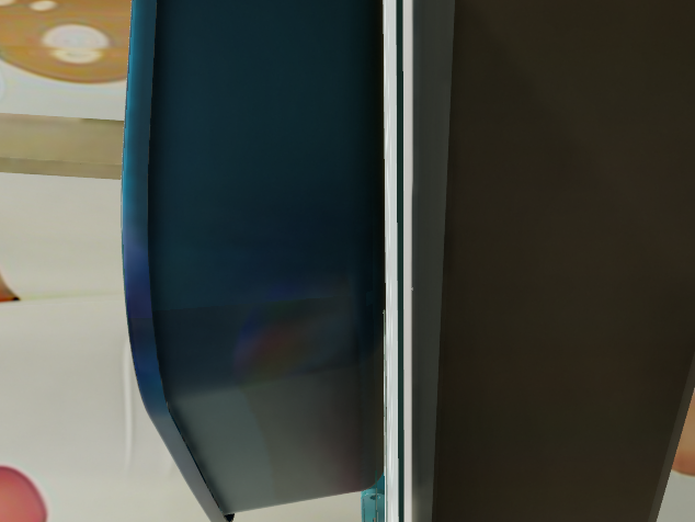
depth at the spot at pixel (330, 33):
38 cm
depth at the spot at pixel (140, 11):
37 cm
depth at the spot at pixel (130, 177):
35 cm
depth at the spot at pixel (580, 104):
8 cm
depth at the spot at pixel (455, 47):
8 cm
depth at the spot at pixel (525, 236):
9 cm
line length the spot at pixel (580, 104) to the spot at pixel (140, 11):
30 cm
